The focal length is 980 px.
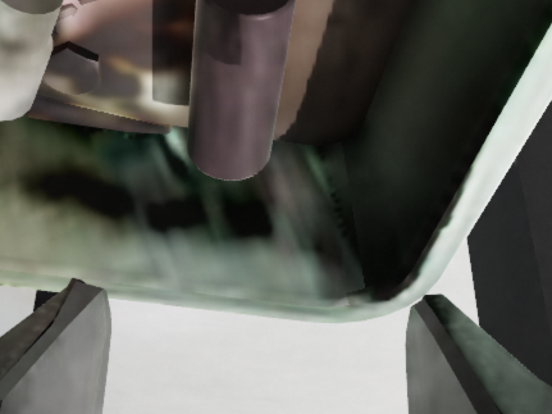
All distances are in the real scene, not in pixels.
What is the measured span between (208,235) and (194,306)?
15 mm

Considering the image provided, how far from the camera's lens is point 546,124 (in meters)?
0.420

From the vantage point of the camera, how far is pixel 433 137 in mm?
184

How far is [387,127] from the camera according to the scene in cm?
20.7

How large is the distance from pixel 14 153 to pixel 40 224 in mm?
18

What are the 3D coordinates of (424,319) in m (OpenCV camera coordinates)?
(0.020, 0.015, 0.132)

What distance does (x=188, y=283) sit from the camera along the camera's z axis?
0.204 m

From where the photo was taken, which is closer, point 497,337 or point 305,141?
point 305,141

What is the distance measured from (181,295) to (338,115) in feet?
0.172

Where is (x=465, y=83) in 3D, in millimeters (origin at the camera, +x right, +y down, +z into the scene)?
(33, -21, 171)

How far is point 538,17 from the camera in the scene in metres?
0.148

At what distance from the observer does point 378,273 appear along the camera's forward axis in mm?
205

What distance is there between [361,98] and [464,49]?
1.70 inches

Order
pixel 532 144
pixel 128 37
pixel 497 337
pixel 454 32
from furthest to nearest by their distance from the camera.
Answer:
pixel 532 144 > pixel 497 337 > pixel 128 37 > pixel 454 32

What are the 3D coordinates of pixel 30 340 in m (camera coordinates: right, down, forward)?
(-0.029, 0.016, 0.116)

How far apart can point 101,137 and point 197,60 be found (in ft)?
0.139

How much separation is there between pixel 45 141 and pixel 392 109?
0.075 m

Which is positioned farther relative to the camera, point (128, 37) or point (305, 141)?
point (305, 141)

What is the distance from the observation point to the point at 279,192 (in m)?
0.219

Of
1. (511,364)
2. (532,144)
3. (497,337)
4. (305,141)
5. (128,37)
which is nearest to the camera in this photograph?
(511,364)

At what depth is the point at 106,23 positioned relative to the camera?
19.6 cm

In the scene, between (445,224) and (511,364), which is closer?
(511,364)

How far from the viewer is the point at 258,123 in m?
0.191
